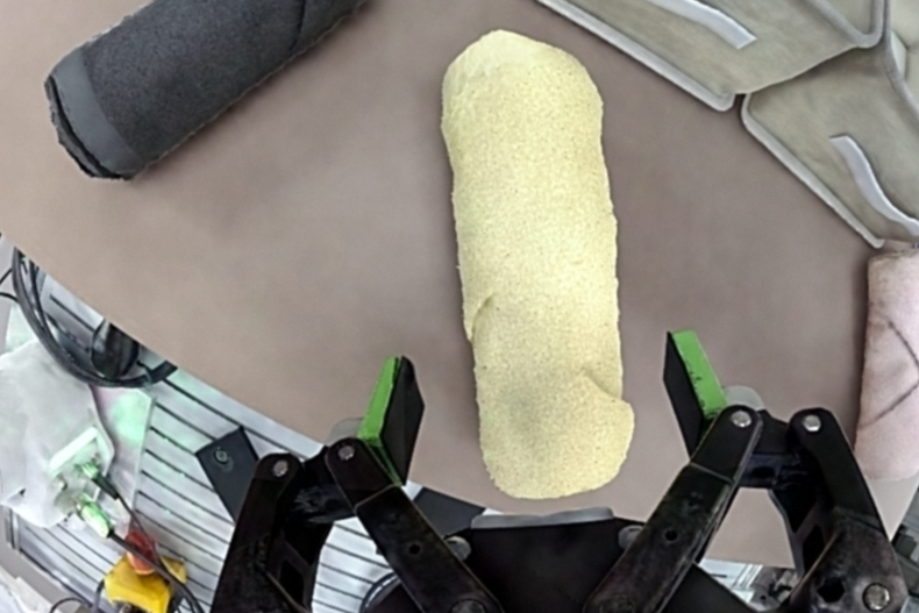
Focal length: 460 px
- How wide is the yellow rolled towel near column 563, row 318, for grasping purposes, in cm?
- My estimate is 7.6 centimeters.
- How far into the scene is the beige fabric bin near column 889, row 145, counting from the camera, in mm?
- Approximately 216 millimeters.
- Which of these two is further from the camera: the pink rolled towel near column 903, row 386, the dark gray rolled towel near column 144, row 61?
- The more distant is the pink rolled towel.
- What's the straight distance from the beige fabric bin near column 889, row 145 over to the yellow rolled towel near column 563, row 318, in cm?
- About 24.5 centimeters, straight-line.
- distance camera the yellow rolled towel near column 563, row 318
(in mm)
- 196 millimeters or so.
